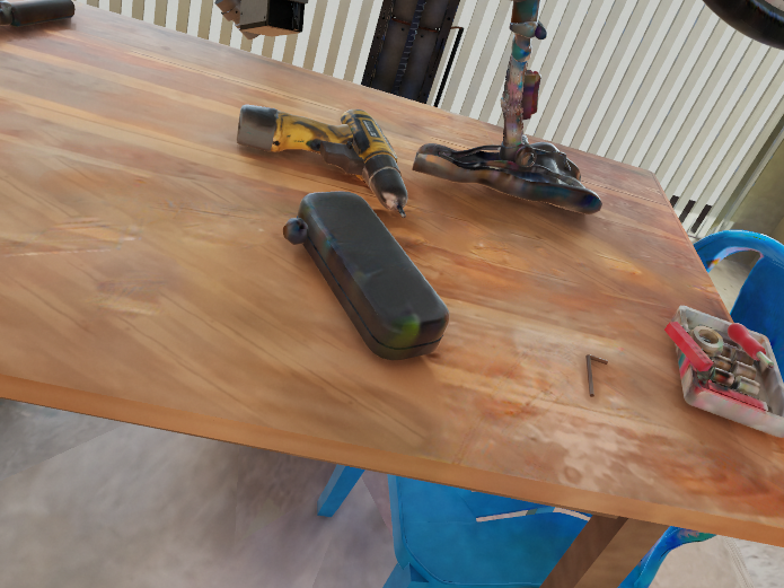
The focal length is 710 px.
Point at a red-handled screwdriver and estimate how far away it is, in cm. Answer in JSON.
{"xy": [748, 343], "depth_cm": 79.3}
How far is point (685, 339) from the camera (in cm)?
78.3
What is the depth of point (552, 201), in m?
0.968
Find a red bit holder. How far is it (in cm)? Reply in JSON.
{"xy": [675, 328], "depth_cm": 79.3}
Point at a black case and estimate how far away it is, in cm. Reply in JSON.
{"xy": [369, 253], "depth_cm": 71.7}
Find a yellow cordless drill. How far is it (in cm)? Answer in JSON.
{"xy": [346, 145], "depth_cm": 89.3}
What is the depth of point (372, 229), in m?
0.752
